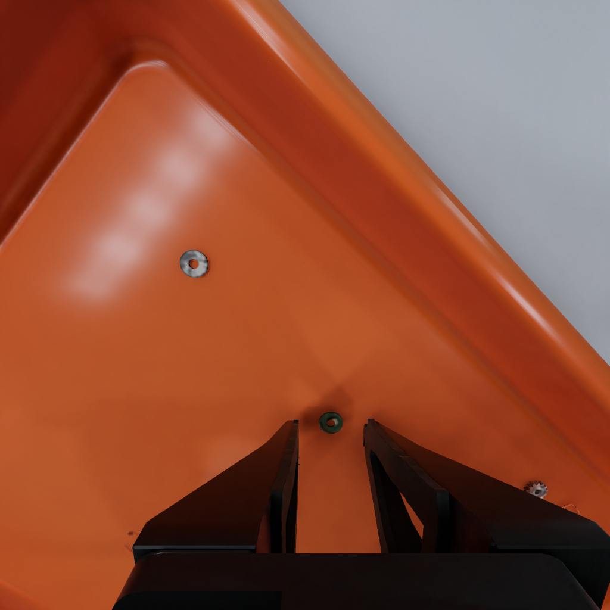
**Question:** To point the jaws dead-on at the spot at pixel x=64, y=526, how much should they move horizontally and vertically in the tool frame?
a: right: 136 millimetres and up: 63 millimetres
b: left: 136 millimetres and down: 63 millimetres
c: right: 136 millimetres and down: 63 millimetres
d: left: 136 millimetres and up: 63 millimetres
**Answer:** b: left: 136 millimetres and down: 63 millimetres

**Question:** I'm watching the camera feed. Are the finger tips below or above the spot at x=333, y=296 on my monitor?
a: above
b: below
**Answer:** b: below

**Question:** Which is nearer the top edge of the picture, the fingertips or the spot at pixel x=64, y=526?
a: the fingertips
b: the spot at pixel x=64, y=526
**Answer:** a: the fingertips

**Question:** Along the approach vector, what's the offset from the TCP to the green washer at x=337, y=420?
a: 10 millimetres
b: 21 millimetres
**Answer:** a: 10 millimetres

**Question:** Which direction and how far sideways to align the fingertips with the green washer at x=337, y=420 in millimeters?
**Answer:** Right: 4 millimetres.

